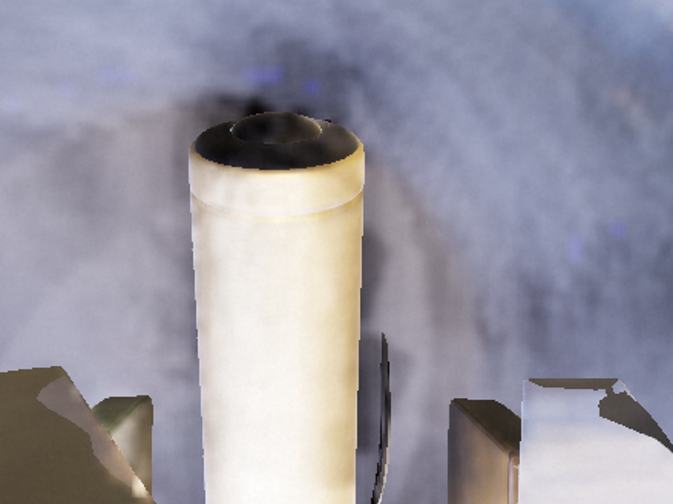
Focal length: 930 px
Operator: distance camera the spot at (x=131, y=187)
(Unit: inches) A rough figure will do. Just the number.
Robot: 5
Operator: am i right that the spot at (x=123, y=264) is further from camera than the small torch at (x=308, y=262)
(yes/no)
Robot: yes
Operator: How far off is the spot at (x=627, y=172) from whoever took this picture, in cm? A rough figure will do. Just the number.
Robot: 12
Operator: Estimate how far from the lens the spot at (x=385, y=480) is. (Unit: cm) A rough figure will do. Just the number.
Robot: 16
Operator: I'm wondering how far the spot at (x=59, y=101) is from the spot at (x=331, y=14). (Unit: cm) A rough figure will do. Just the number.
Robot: 4
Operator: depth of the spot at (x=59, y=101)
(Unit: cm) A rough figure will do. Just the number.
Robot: 13
